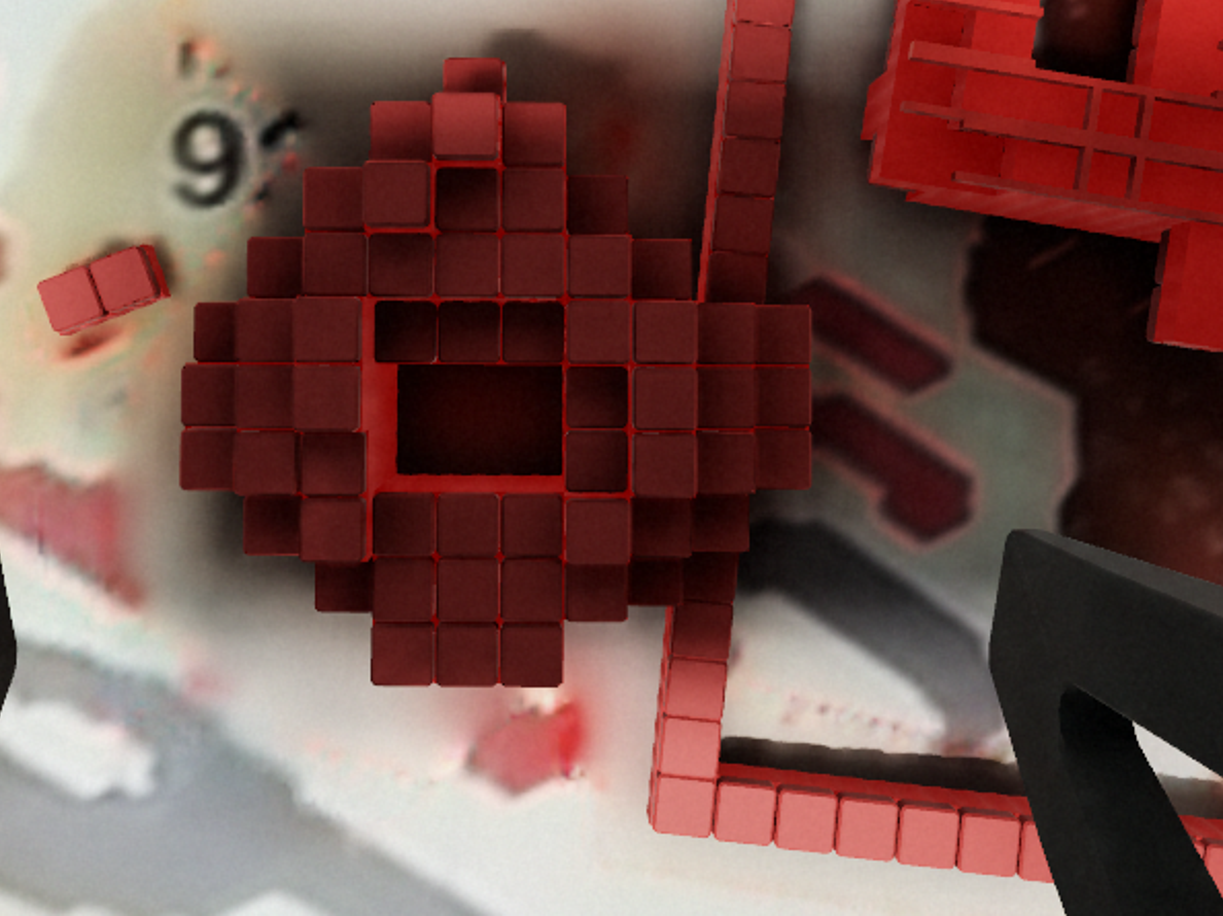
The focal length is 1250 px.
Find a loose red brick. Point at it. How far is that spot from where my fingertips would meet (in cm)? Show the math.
Where the fingertips would meet: pixel (501, 593), depth ≈ 11.1 cm
Loose red brick: pixel (143, 278), depth ≈ 15.6 cm
Forward = object depth - fingertip depth = 15.6 - 11.1 = 4.5 cm
Right of the fingertips ≈ -4.6 cm
Down from the fingertips ≈ -2.9 cm
Straight-line distance = √(forward² + right² + down²) = √(4.5² + (-4.6)² + (-2.9)²) = 7.1 cm
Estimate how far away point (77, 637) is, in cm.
15.9
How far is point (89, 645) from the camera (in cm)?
15.9
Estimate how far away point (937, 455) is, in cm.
16.0
